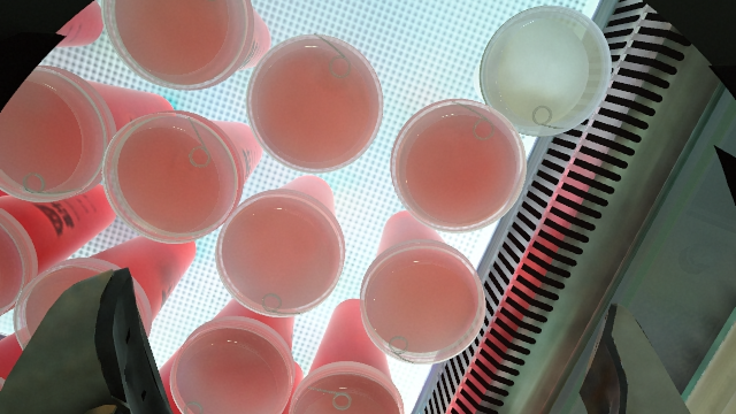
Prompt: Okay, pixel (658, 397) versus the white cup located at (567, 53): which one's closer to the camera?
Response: Pixel (658, 397)

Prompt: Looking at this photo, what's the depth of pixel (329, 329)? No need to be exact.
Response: Approximately 19 in

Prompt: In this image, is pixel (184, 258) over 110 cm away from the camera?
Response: No

